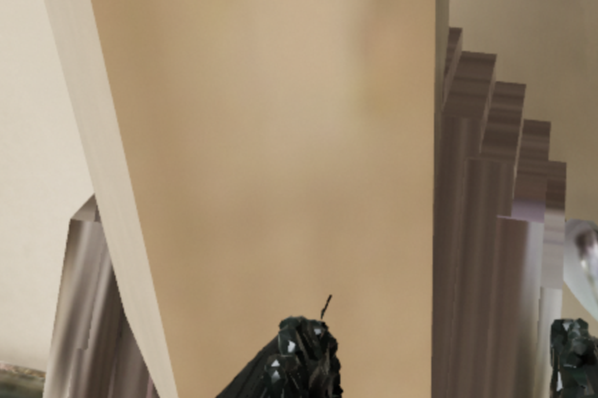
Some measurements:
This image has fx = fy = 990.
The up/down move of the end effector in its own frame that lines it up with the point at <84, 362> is 6.1 centimeters down.
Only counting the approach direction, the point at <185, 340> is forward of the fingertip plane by 2.1 centimeters.
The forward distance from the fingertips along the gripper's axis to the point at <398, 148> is 2.7 centimeters.
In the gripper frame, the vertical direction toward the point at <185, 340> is down.
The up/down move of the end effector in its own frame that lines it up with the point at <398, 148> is 0.9 centimeters up.
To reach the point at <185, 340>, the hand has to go left.
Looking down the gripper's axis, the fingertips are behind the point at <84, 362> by 6.2 centimeters.
